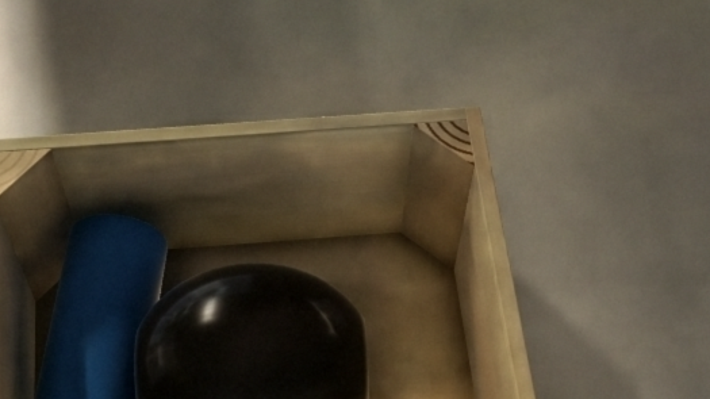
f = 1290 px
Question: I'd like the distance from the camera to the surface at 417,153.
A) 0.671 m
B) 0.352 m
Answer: B)

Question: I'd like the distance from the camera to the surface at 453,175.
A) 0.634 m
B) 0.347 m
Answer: B)

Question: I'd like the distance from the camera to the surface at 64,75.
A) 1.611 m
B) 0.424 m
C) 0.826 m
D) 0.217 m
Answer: B)

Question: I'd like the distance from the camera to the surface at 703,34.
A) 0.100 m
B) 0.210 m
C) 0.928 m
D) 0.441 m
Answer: D)

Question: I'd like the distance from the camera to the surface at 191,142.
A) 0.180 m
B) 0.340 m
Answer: B)

